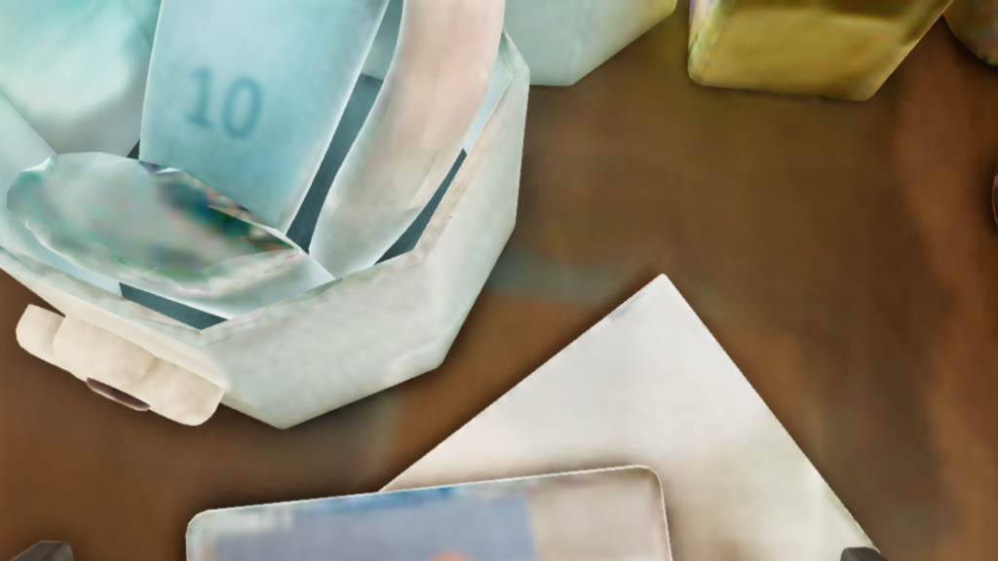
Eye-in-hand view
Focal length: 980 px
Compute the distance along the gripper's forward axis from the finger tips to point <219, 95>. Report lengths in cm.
2.8
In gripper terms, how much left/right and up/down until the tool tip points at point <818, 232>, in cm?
right: 5.1 / up: 2.0
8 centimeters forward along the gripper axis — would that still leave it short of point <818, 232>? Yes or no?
no
